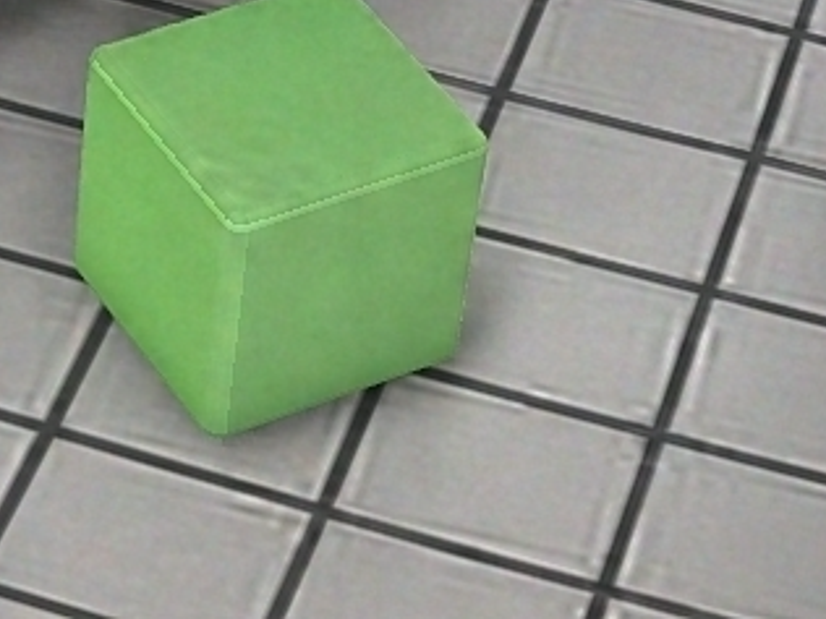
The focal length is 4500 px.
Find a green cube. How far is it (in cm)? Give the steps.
Pixel: (317, 278)
Edges: (216, 10), (344, 394)
Size in the image = √((344 − 216)² + (394 − 10)²) = 405 px
Physical size ≈ 6.8 cm
Depth = focal length × physical size ÷ size in the image = 4500 × 6.8 ÷ 405 = 75.6 cm
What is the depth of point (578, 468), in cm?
74.9
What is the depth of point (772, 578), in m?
0.731
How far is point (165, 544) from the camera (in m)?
0.729
